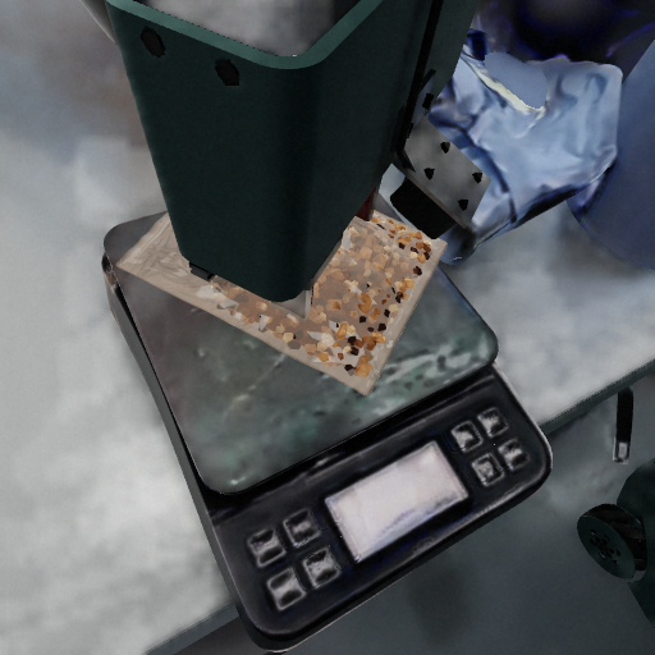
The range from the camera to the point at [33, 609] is 23 cm.
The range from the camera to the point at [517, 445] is 27 cm.
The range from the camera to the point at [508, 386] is 29 cm.
